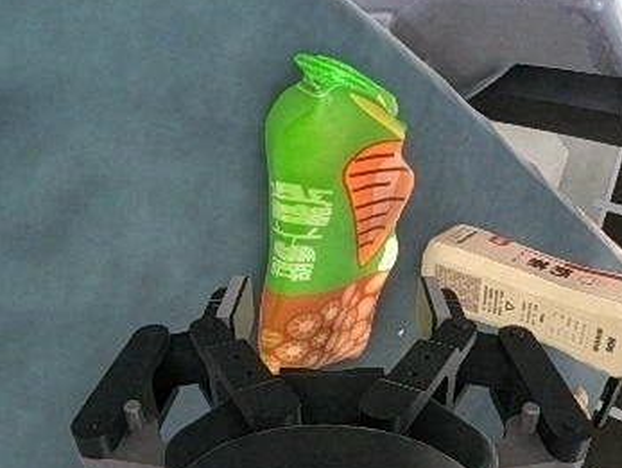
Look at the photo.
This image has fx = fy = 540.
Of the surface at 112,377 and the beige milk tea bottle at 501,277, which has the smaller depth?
the surface at 112,377

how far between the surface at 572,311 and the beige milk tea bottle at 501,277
5.8 cm

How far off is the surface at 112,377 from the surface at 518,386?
12.0 cm

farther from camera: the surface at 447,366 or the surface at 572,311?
the surface at 572,311

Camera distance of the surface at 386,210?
29.6 cm

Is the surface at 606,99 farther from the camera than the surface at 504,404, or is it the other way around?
the surface at 606,99

